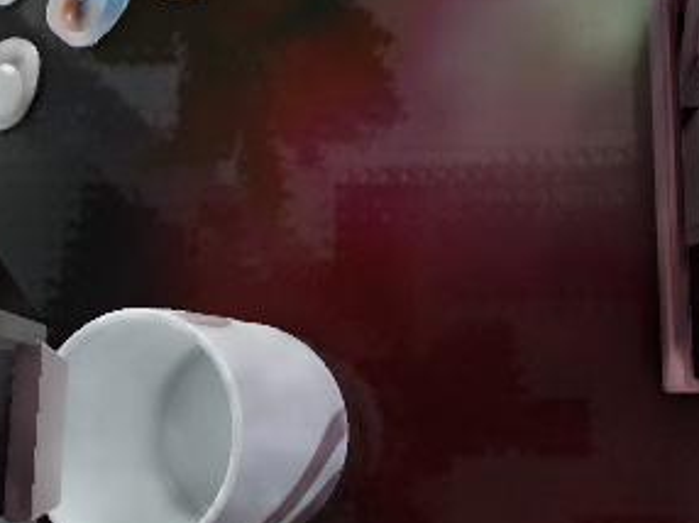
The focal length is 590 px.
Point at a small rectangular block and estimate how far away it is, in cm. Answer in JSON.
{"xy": [42, 463], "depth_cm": 15.3}
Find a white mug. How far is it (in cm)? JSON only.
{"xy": [208, 397], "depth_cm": 27.8}
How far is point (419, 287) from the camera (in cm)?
25.2
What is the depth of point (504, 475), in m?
0.230
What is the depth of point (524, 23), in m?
0.249
